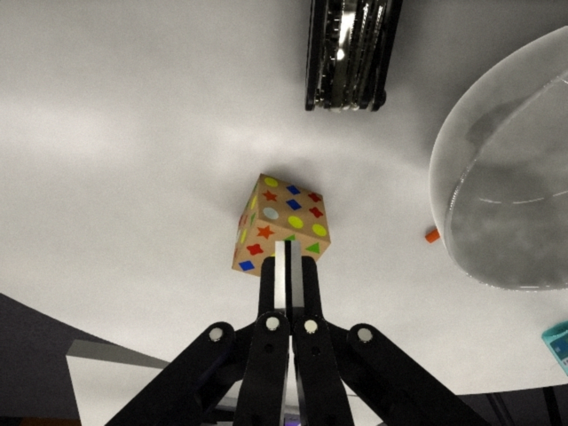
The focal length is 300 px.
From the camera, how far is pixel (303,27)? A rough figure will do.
The camera is 17 centimeters from pixel (303,27).
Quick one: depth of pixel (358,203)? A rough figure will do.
Estimated at 25 centimeters.
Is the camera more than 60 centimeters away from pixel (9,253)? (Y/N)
N
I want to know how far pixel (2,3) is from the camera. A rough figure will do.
It's roughly 16 centimeters from the lens.
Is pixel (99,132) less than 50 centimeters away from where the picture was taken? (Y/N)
Y
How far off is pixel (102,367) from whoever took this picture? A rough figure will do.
Close to 45 centimeters.
